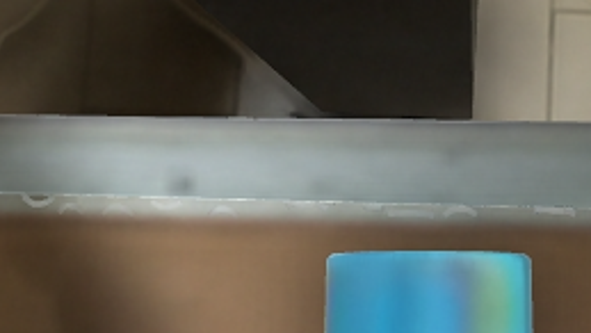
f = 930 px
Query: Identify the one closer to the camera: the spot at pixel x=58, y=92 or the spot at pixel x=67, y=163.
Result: spot at pixel x=67, y=163
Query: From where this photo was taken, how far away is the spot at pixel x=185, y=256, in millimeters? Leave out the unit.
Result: 111
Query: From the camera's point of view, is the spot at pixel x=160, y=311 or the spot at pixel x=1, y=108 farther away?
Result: spot at pixel x=1, y=108
